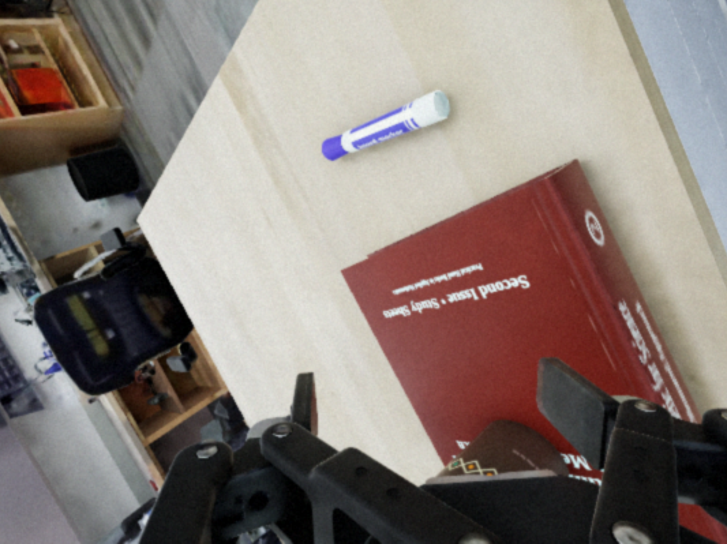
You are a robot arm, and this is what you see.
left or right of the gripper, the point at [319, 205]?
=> left
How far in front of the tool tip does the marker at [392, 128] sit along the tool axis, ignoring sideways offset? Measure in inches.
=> Around 5.6in forward.
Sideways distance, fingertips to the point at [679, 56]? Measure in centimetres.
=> For the point at [679, 56]: 20.9cm right.
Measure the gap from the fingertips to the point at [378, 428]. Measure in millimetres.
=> 363mm in a straight line.
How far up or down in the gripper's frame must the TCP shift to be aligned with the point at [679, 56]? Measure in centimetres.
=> Go 16.9cm up.
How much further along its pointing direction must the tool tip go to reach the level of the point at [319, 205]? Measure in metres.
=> It's 0.252m.
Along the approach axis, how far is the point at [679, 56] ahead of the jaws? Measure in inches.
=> Estimated 5.6in.
